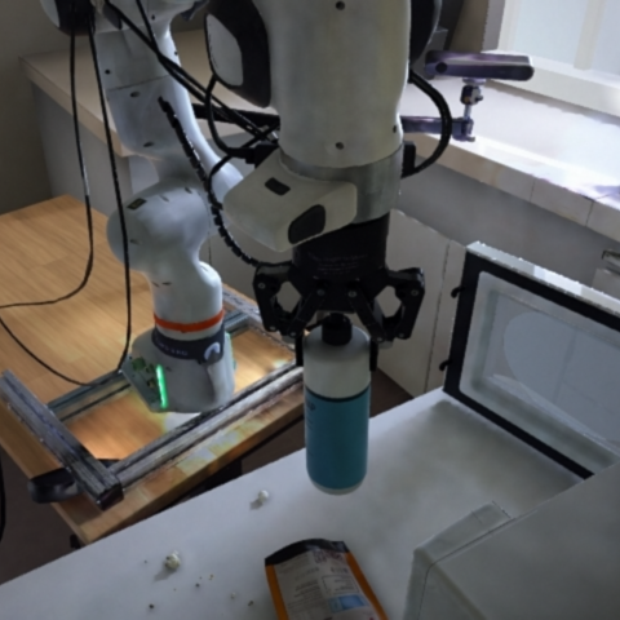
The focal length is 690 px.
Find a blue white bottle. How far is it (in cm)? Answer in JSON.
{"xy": [341, 401], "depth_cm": 61.7}
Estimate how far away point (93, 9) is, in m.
0.777
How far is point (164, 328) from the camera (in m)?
1.088
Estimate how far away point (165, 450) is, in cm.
109.9
